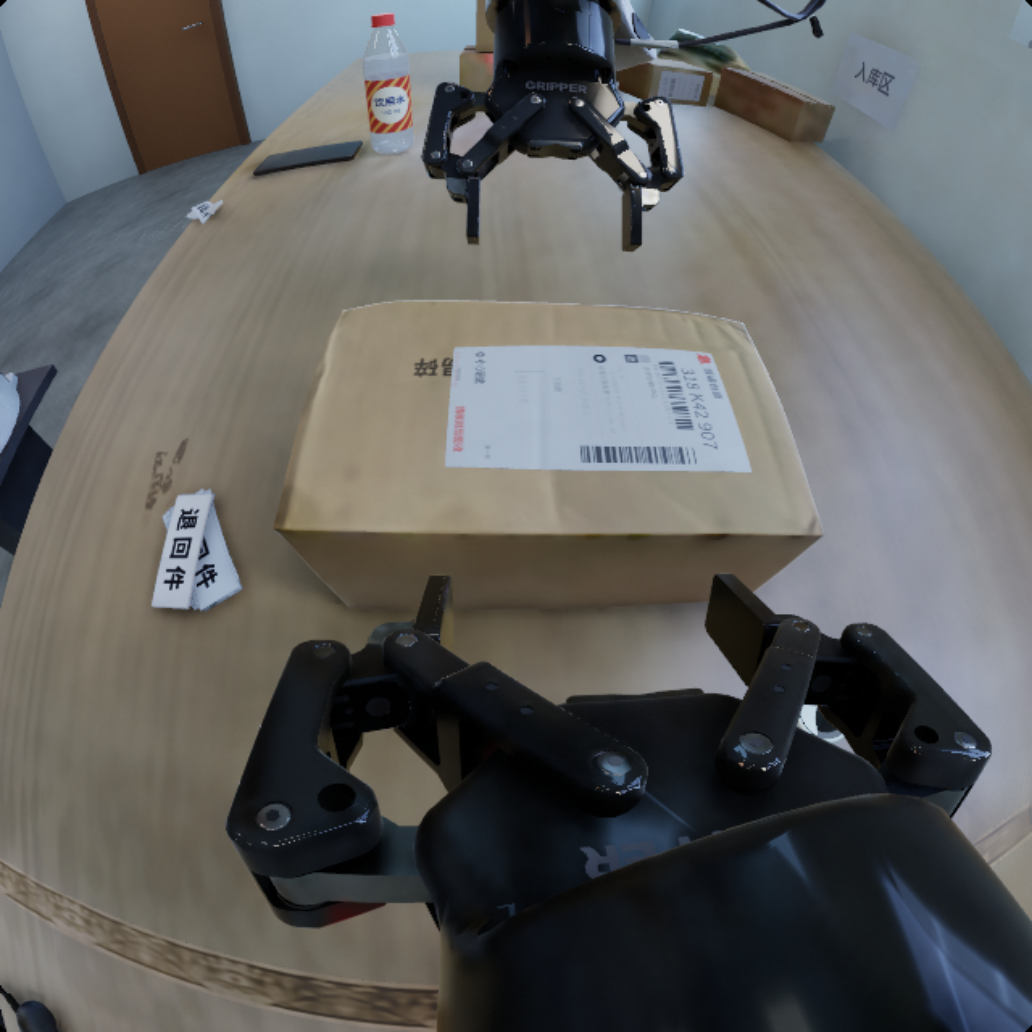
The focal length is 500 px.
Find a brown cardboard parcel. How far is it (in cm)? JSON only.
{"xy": [576, 494], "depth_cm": 19.6}
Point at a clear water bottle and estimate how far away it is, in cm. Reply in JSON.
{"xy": [391, 63], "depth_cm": 44.7}
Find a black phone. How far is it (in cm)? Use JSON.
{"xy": [307, 155], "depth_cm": 57.2}
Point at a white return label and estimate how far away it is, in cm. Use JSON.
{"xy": [189, 528], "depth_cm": 27.8}
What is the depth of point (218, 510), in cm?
29.6
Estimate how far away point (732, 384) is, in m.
0.229
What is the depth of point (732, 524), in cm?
19.4
